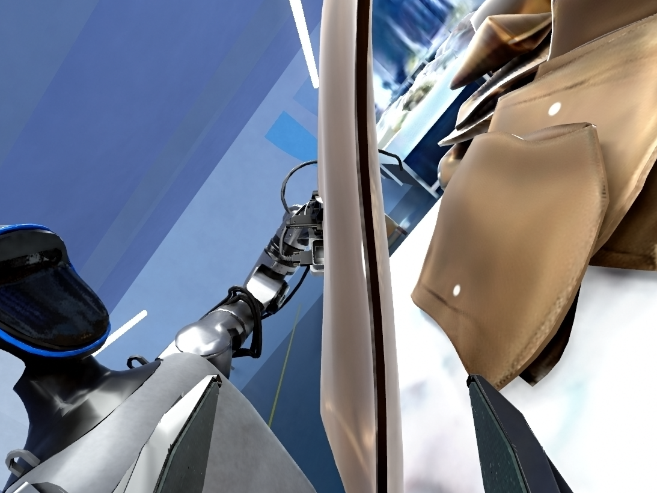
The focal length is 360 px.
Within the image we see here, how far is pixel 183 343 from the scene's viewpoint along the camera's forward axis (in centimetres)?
46.0

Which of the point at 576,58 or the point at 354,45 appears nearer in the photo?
the point at 354,45

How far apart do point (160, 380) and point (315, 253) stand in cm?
23.8

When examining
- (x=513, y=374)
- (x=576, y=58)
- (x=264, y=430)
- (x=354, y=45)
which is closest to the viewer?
(x=354, y=45)

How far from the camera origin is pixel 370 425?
0.213 metres

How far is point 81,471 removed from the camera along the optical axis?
26.5 cm

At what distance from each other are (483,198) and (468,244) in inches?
2.83

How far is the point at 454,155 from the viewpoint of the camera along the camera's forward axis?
3.372 ft

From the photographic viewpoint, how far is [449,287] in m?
0.588

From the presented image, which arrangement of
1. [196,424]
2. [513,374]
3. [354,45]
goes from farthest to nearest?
[513,374] → [354,45] → [196,424]

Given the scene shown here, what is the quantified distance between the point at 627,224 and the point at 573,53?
0.956 ft

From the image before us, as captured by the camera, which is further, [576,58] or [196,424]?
[576,58]

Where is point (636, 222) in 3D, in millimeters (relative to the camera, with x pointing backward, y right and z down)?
(-352, 314, -24)

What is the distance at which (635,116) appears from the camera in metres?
0.359

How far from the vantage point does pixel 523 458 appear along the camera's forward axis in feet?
0.278

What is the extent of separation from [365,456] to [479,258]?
35.7 cm

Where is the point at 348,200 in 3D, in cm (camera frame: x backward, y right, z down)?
(-24.5, 1.4, -3.1)

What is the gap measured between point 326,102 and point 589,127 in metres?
0.285

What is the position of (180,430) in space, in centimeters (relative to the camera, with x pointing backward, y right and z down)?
(-9.7, -3.9, 4.8)

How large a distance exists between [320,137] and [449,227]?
1.117 feet

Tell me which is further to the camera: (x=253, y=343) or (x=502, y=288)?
(x=253, y=343)

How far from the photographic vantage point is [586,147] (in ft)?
1.192

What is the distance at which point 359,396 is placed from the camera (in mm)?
245
